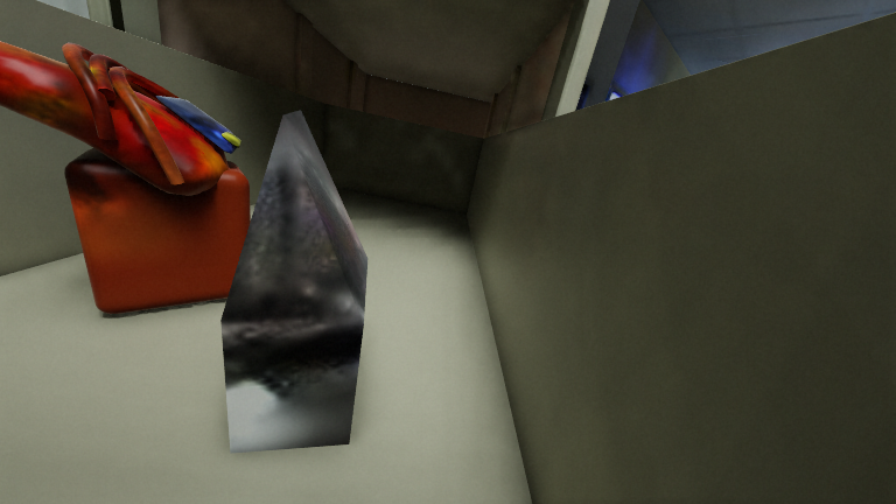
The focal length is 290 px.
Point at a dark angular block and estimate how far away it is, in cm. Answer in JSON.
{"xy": [287, 309], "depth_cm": 9.9}
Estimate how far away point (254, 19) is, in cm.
38.1
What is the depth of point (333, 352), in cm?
10.6
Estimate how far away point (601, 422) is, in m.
0.087
